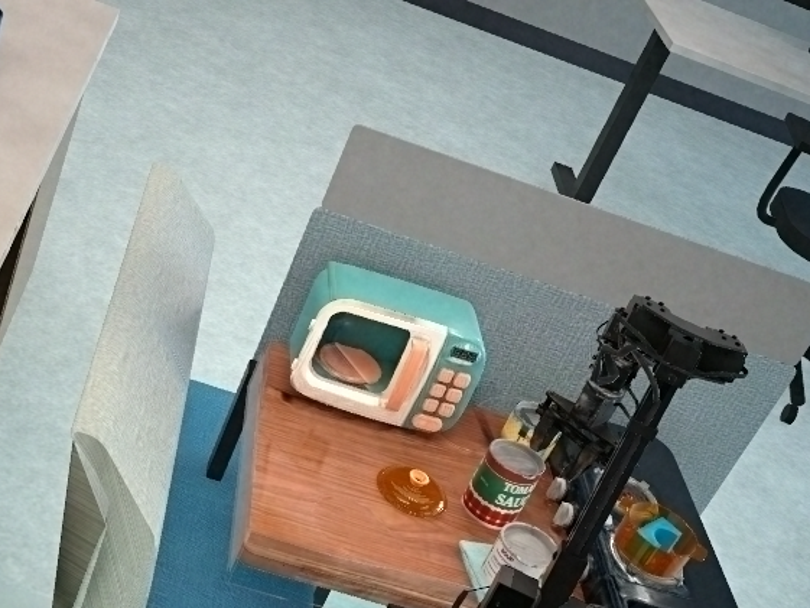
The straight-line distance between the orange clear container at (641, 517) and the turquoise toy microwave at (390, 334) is 36 cm.
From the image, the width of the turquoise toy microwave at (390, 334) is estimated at 23 cm.
